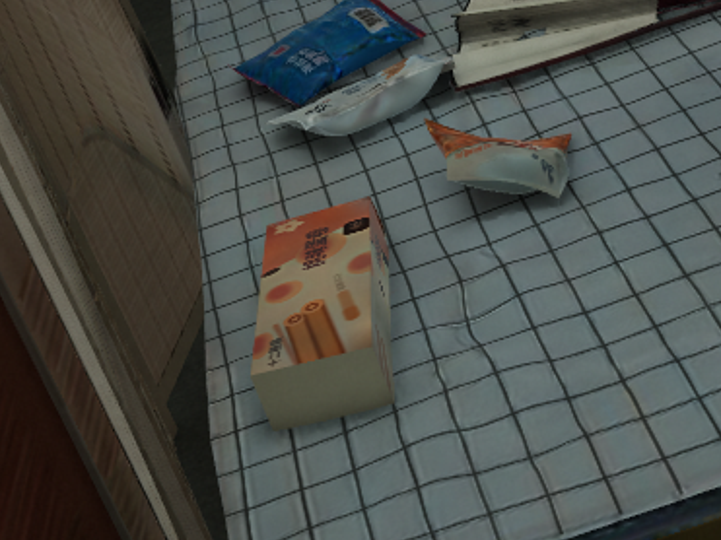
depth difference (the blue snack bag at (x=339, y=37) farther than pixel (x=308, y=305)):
0.4 m
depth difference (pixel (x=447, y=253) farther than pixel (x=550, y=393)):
0.2 m
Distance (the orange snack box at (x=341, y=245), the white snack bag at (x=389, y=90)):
0.3 m
